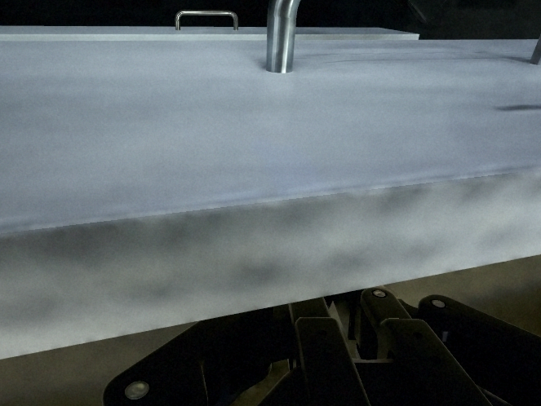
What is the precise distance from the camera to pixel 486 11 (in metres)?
0.937

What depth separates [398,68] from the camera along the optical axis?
0.113 m

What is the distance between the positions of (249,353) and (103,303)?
8.4 centimetres

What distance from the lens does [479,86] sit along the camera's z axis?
0.095 meters

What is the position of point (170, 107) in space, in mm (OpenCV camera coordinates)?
(-20, -19, 68)

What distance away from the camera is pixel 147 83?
3.30 inches

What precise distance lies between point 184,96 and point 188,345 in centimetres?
6.4

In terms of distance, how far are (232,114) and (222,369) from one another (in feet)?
0.238

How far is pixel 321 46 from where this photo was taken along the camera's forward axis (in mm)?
150

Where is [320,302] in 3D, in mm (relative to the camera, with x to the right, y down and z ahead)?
(17, 33, 116)

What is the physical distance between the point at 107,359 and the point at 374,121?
0.209 metres

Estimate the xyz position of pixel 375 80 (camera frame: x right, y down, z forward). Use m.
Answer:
(0.029, -0.034, 0.096)

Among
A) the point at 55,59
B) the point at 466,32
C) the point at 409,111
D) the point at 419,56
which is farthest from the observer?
the point at 466,32

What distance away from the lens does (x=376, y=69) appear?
0.109 meters

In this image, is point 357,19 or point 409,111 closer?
point 409,111

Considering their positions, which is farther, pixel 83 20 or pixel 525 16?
pixel 525 16

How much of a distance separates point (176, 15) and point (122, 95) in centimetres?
59.1

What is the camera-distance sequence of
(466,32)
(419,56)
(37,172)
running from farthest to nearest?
(466,32)
(419,56)
(37,172)

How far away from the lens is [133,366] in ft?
0.274

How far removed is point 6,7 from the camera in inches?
25.41

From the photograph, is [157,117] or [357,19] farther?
[357,19]

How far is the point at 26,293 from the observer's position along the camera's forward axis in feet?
0.121

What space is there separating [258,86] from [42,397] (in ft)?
0.754
